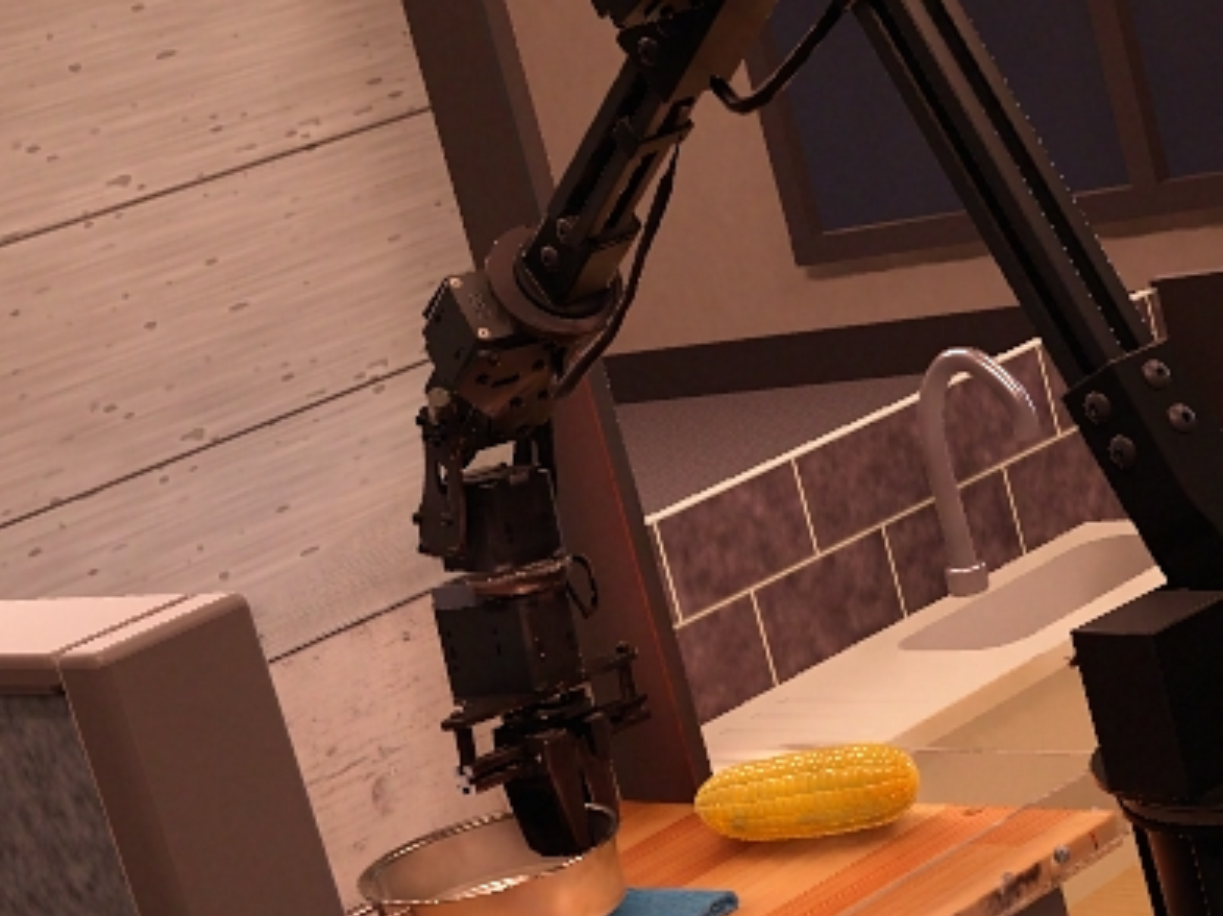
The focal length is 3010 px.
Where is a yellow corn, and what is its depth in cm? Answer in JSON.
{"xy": [755, 801], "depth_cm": 115.4}
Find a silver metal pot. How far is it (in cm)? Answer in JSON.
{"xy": [464, 870], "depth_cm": 114.2}
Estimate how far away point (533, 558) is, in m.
1.109
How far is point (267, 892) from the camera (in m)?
0.668
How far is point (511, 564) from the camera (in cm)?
110.5
